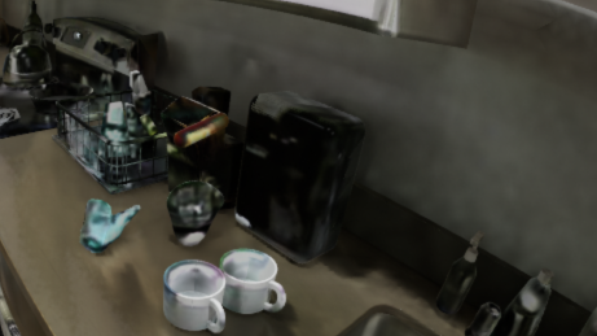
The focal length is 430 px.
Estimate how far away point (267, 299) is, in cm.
65.4
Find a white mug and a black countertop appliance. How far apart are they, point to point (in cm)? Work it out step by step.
White mug: pixel (201, 282), depth ≈ 66.0 cm
Black countertop appliance: pixel (307, 138), depth ≈ 67.8 cm
Gap across the image ≈ 28.0 cm
Depth gap = 67.8 - 66.0 = 1.8 cm
Distance = sqrt(gap across the image^2 + depth gap^2) = sqrt(28.0^2 + 1.8^2) = 28.1 cm
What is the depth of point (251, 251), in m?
0.69
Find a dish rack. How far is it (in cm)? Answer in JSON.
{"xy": [145, 156], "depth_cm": 107.2}
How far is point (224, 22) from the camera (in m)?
1.06
